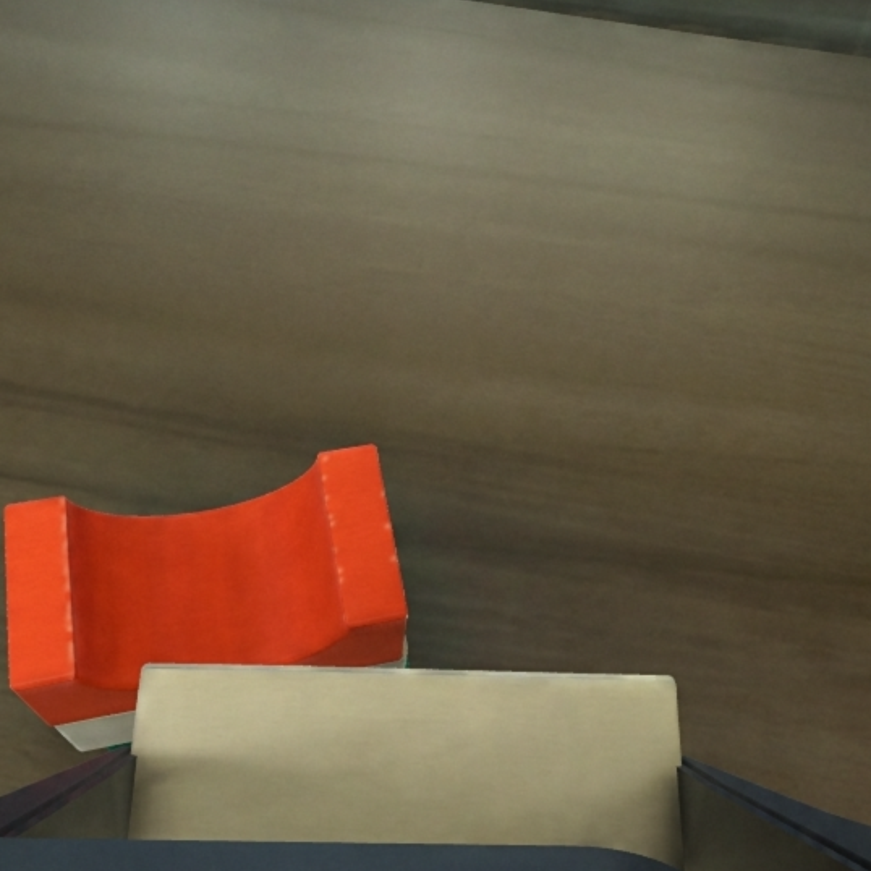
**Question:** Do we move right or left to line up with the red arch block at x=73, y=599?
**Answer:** Compared with the jaws, the red arch block at x=73, y=599 is off to the left.

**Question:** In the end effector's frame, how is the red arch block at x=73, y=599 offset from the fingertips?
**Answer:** The hand-frame displacement from the fingertips to the red arch block at x=73, y=599 is 5.0 cm to the left, 1.8 cm down and 4.9 cm forward.

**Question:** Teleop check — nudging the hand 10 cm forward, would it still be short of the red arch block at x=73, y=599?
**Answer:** no

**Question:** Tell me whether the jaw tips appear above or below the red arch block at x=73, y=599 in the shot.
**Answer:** The jaw tips appear below the red arch block at x=73, y=599 in the shot.

